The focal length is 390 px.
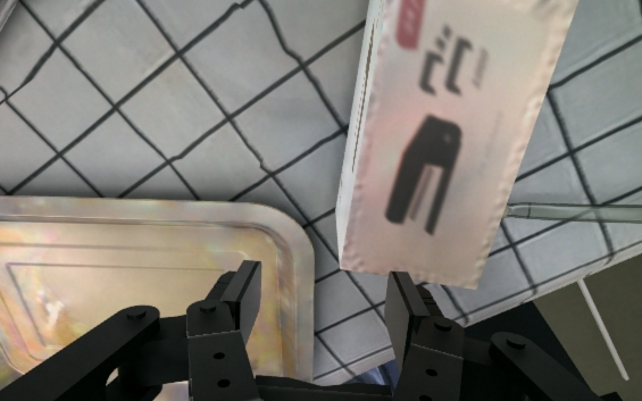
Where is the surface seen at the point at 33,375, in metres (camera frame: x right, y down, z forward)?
(-0.061, 0.037, 0.080)

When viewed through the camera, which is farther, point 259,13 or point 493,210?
point 259,13

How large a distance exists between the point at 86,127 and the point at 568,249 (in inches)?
11.26

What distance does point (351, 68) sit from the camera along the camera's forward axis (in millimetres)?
195

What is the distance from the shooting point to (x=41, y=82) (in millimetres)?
202

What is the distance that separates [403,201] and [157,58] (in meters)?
0.140

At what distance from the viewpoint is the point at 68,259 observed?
24.8 cm

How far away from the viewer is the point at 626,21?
181mm

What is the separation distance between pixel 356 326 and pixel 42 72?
0.785 ft

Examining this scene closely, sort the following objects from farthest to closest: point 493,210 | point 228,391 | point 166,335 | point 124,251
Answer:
point 124,251 > point 493,210 > point 166,335 > point 228,391

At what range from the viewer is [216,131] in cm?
21.1

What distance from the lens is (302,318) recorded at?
0.807 ft

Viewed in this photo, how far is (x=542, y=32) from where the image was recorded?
13.1 cm

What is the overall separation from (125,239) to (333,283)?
135 mm

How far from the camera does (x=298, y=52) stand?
192 millimetres

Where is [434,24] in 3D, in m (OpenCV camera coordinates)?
(0.038, -0.059, 0.132)
